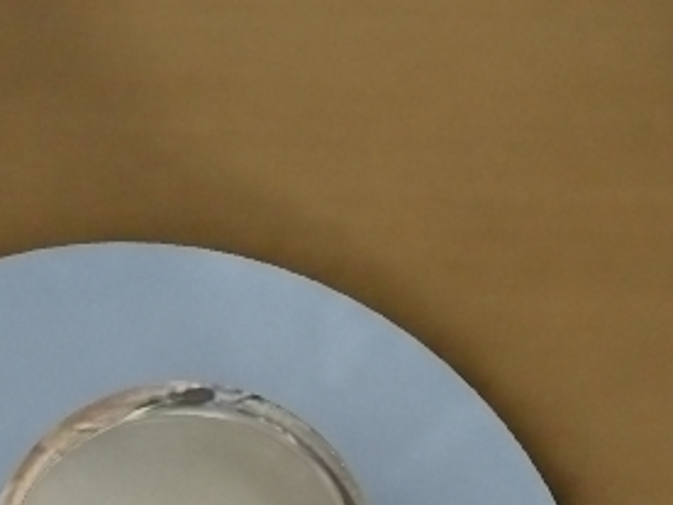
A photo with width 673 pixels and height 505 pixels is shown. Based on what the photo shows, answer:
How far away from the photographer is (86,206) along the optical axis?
0.479 m

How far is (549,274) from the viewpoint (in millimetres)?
484

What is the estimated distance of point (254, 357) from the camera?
46.0cm

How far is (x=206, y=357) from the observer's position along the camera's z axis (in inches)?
18.12

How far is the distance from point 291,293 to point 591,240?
0.204ft

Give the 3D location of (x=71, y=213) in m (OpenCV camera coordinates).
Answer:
(-0.047, -0.007, 0.478)

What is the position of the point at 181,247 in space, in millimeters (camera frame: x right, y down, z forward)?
(-27, -1, 459)

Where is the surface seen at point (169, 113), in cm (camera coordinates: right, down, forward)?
(-3.0, -2.5, 48.7)

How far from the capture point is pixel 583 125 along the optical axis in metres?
0.496

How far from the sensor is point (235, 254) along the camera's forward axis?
47.9cm

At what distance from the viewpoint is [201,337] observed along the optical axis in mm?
460

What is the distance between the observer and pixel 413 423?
0.457m

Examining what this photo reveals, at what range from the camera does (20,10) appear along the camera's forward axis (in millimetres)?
490
